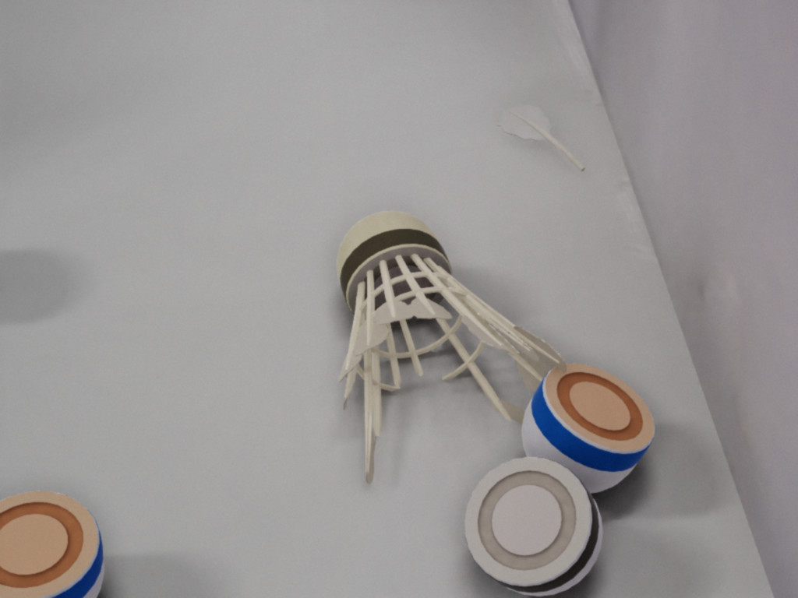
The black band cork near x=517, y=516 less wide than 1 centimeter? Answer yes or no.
no
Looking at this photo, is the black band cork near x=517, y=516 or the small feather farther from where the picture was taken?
the small feather
